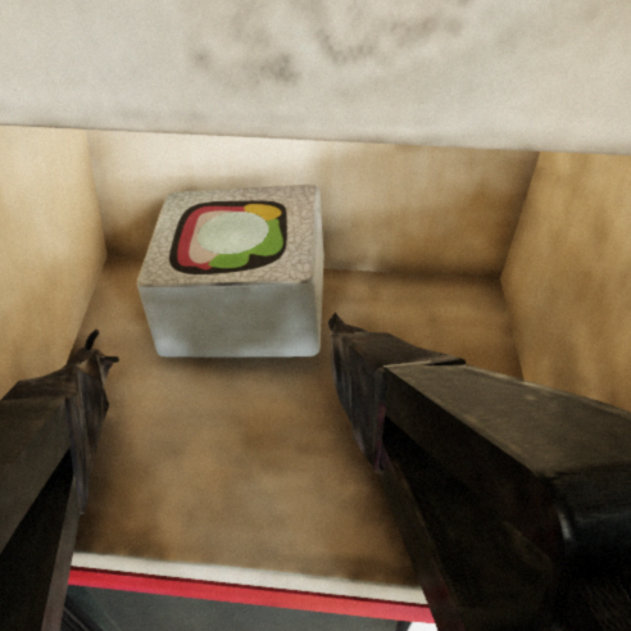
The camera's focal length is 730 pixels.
Operator: Given the white sushi slice seen at (203,257) and the spot at (402,252), return the one closer to the camera.
Robot: white sushi slice seen at (203,257)
Operator: what is distance of the spot at (39,567) to the camera
Use centimeters. Round it.
Robot: 11
Operator: Which lies at the greater depth: the spot at (196,214) or the spot at (105,0)?
Robot: spot at (196,214)
Operator: From the camera, how far is the spot at (491,204)? Use centimeters. Round it.
Robot: 18
Operator: Give the depth of the spot at (432,508) relative to the camera. Use centimeters. Round it.
Robot: 12
